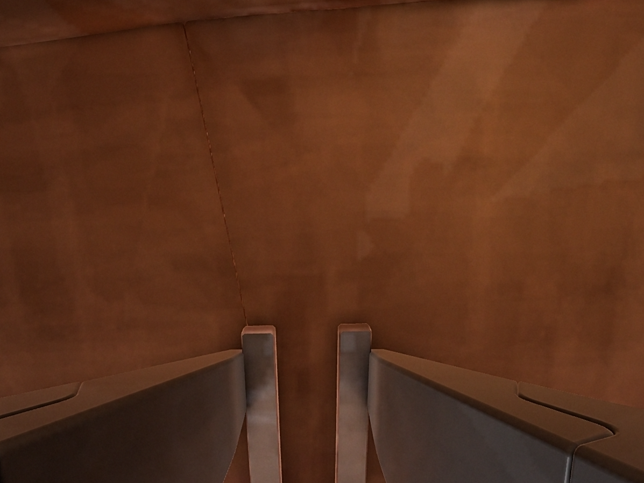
Q: How far does pixel column 31, row 249 lie from the point of view of this shot?
A) 5.6 centimetres B) 8.2 centimetres
A: B)
Q: What's the z-distance of pixel column 632, row 391 from the camera?
A) 9.7 centimetres B) 6.6 centimetres
A: A)
Q: So how far away from us is pixel column 376, row 136 in this picture?
A) 8.0 centimetres B) 3.9 centimetres
A: A)
Q: What's the z-distance of pixel column 489, row 5 from the camera?
A) 7.4 centimetres B) 3.7 centimetres
A: A)
Q: How far back from the lens is pixel column 557, row 267?
A) 13.9 centimetres B) 3.5 centimetres C) 8.8 centimetres D) 5.6 centimetres
A: C)
Q: Report the depth value at pixel column 9, row 374.
A) 8.9 centimetres B) 28.1 centimetres C) 15.8 centimetres
A: A)
Q: Guess how far pixel column 383, row 309 is from the lens.
A) 9.0 centimetres B) 4.4 centimetres
A: A)
